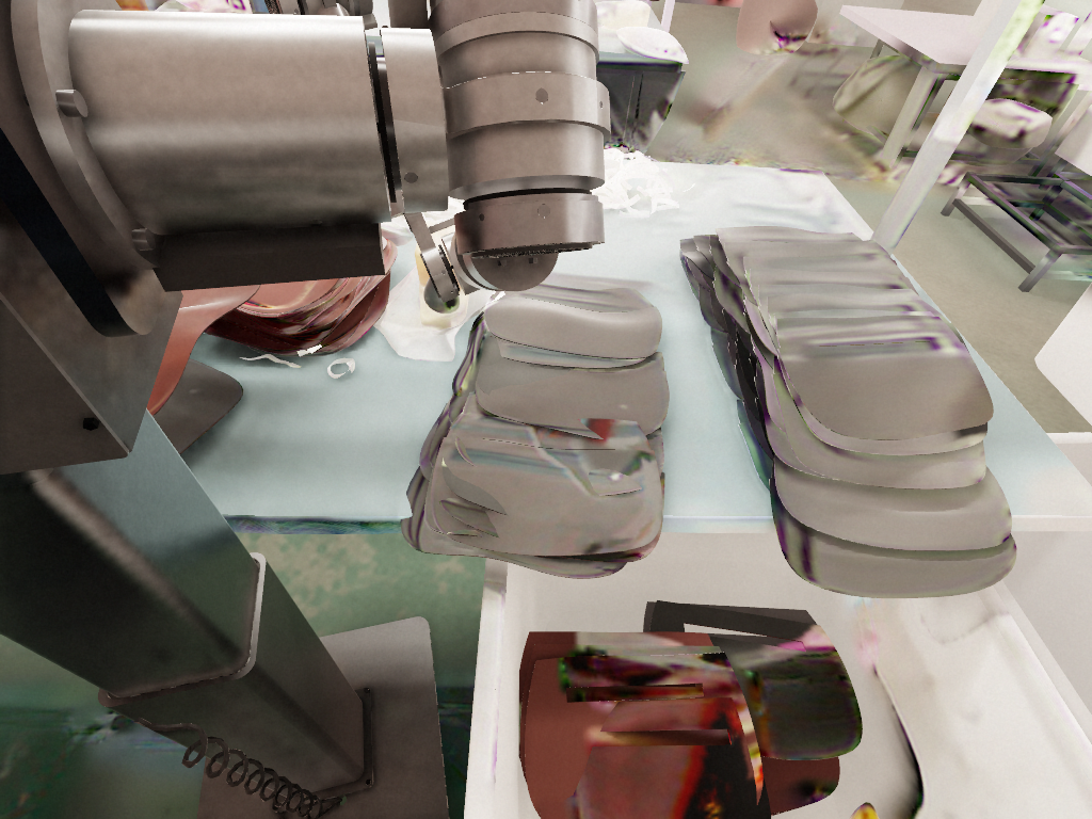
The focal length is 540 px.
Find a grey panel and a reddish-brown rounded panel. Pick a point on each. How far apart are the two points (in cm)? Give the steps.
Grey panel: at (559, 493), depth ≈ 73.5 cm
Reddish-brown rounded panel: at (562, 747), depth ≈ 72.8 cm
Gap across the image ≈ 34.3 cm
Depth gap = 73.5 − 72.8 = 0.7 cm
Distance = √(gap across the image² + depth gap²) = √(34.3² + 0.7²) = 34.3 cm
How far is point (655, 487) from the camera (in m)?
0.748
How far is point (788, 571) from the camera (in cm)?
108.9
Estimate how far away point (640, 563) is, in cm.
105.9
